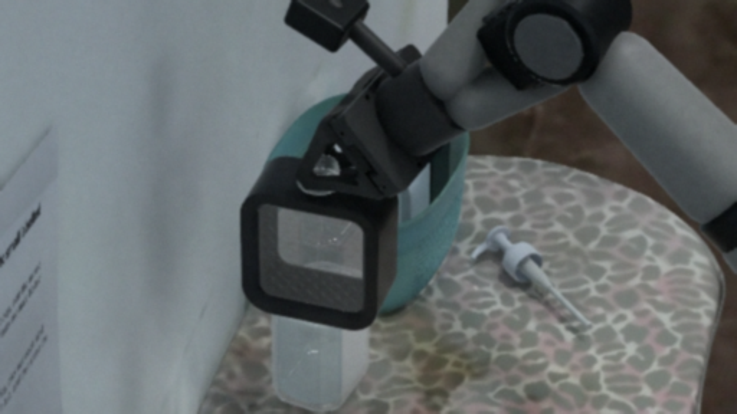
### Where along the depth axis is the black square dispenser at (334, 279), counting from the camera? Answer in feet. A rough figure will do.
6

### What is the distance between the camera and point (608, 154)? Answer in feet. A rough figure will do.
11

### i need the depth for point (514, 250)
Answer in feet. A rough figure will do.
7

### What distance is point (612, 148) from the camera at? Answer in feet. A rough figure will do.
11

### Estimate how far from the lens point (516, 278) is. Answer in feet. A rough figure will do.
7

